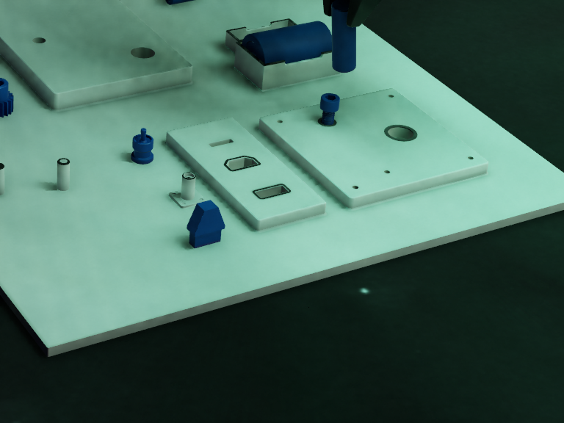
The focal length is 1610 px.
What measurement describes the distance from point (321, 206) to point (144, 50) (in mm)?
219

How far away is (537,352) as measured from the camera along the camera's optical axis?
2.955 feet

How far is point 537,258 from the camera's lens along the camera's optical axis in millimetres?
981

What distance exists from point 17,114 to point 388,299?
0.29 m

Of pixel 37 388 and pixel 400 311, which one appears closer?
pixel 37 388

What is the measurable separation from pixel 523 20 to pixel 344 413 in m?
0.53

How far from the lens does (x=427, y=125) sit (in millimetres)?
1079

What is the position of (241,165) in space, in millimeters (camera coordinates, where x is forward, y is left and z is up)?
(1025, 26, 29)

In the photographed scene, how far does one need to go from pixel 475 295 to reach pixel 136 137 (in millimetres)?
240

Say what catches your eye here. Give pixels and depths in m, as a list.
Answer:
- small blue bolt [328, 111]: 1.060 m
- small blue stepped cylinder [143, 147]: 1.015 m
- small blue block [208, 232]: 0.944 m
- large blue cylinder [316, 32]: 1.134 m

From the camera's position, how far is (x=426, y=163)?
1.04 m

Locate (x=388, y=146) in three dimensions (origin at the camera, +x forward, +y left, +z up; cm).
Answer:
(105.1, -7.0, 4.2)

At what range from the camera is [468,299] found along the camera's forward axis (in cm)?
93.8

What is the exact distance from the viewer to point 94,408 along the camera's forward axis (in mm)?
825

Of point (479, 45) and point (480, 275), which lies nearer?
point (480, 275)

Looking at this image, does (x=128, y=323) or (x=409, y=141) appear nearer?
(x=128, y=323)

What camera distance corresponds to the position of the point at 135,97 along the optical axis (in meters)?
1.09

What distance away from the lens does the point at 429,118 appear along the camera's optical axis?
1.09 meters
